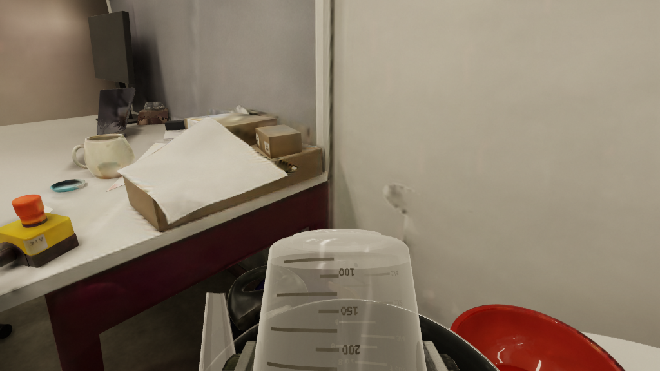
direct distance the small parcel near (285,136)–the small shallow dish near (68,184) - 58 cm.
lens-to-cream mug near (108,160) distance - 88 cm.
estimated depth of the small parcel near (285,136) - 83 cm.
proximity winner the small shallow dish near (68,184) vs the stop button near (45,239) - The stop button.
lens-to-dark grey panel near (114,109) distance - 130 cm.
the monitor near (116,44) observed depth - 142 cm.
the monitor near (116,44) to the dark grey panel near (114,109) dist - 33 cm.
